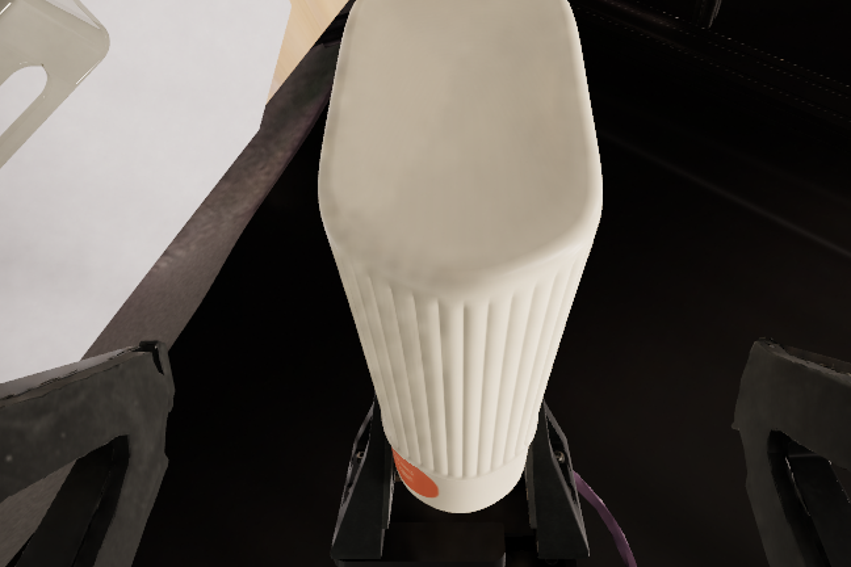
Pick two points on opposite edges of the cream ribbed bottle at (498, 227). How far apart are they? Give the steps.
Actual span ≈ 5.0 cm
Endpoints: (333, 255), (601, 210)
Span in the image = √((601 − 333)² + (255 − 210)²) = 272 px
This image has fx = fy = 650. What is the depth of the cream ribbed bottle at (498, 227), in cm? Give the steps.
Depth = focal length × actual span ÷ span in the image = 650 × 5.0 ÷ 272 = 11.9 cm
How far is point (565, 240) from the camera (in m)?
0.12
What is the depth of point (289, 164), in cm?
161.0
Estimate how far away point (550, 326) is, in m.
0.14
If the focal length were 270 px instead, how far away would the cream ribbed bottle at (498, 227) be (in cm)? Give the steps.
Depth = focal length × actual span ÷ span in the image = 270 × 5.0 ÷ 272 = 5.0 cm
